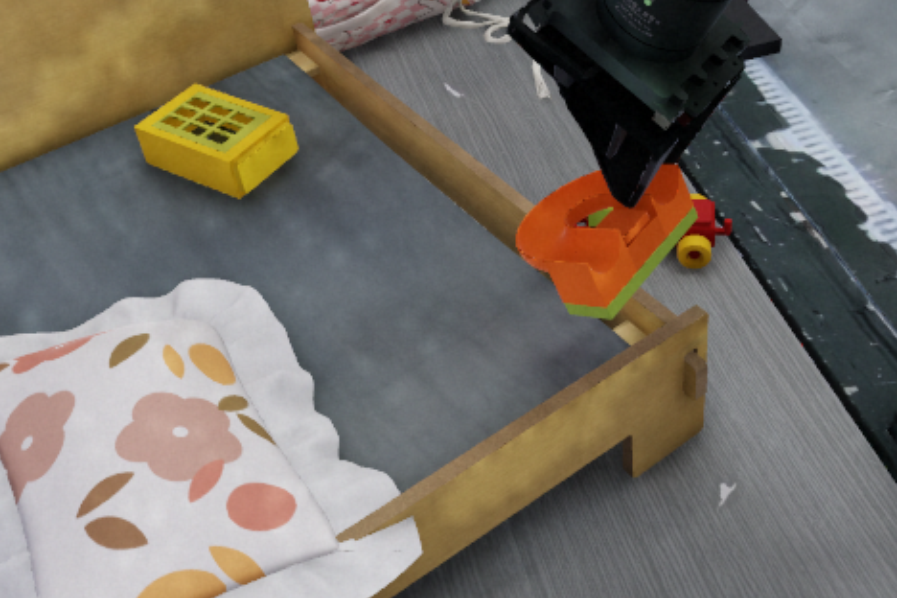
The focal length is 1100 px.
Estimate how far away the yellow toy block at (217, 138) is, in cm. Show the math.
Real size ≈ 10.7 cm
Endpoints: (151, 113), (283, 164)
Size in the image = √((283 - 151)² + (164 - 113)²) = 142 px
Depth = focal length · real size / size in the image = 1100 · 10.7 / 142 = 82.9 cm
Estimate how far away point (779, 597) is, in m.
0.629
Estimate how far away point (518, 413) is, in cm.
63.6
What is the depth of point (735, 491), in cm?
68.4
